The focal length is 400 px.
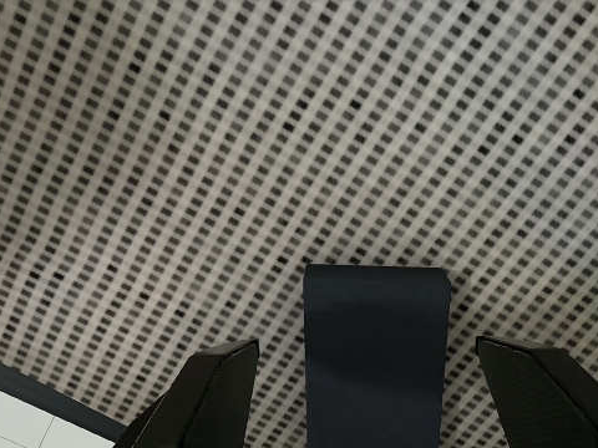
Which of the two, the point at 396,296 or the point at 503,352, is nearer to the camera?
the point at 503,352

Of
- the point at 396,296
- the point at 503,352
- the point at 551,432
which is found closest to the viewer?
the point at 551,432

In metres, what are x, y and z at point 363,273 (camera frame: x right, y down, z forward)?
(0.020, 0.016, 0.124)

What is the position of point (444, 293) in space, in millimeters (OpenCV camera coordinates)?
(44, 22, 118)

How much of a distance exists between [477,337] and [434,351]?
0.020 m

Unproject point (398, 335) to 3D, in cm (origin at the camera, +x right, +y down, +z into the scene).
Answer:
(3.1, 3.6, 12.3)

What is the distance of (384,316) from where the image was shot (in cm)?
12.2

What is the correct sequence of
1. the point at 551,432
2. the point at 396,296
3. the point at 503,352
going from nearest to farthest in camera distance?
the point at 551,432, the point at 503,352, the point at 396,296

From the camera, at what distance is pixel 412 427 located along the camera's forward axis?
13.2cm

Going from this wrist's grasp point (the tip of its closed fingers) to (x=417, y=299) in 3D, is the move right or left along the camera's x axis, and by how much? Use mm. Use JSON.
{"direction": "right", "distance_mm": 18}

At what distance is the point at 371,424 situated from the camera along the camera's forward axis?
133 mm

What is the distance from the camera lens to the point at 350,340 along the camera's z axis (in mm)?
125

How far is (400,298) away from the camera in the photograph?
0.393 ft

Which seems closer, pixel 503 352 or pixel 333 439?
pixel 503 352

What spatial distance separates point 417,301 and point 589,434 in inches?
2.46

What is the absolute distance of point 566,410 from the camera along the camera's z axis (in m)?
0.064

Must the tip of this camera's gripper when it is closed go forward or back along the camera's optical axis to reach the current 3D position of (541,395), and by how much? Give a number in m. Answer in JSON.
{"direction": "back", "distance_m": 0.040}

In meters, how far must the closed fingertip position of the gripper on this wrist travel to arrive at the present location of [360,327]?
0.011

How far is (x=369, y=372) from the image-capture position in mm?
127

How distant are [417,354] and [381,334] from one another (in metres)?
0.014

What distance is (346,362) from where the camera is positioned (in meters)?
0.127

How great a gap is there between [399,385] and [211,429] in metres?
0.075

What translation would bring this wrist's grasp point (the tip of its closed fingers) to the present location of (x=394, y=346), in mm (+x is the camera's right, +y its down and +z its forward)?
(11, 6, 12)

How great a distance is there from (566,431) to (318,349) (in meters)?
0.074

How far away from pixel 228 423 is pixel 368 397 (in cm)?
6.2

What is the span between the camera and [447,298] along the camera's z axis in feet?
0.388

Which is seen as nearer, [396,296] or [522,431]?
[522,431]
